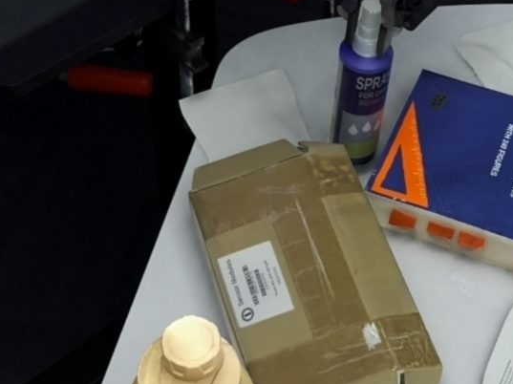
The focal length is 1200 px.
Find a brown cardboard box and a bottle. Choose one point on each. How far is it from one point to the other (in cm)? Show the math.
Brown cardboard box: pixel (331, 360), depth ~ 101.9 cm
Bottle: pixel (369, 84), depth ~ 111.7 cm
Offset across the image ~ 24.3 cm
Depth offset = 111.7 - 101.9 = 9.8 cm
Total distance = sqrt(offset across the image**2 + depth offset**2) = sqrt(24.3**2 + 9.8**2) = 26.2 cm
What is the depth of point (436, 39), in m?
1.352
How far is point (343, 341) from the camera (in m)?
1.029
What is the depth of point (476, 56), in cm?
133.0
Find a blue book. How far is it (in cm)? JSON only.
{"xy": [480, 199], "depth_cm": 115.3}
